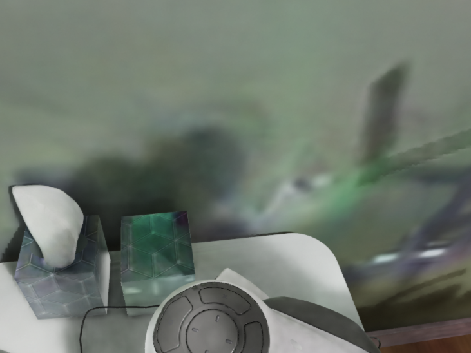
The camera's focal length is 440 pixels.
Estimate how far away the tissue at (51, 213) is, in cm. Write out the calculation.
Physical size ≈ 12.7 cm
Opposite edges: (37, 184), (74, 258)
Size in the image = √((74 - 37)² + (258 - 184)²) = 83 px
Distance from the camera = focal length × physical size / size in the image = 440 × 12.7 / 83 = 67.3 cm
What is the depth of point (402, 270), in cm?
111.5
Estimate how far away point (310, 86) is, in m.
0.636
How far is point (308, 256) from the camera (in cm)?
83.3
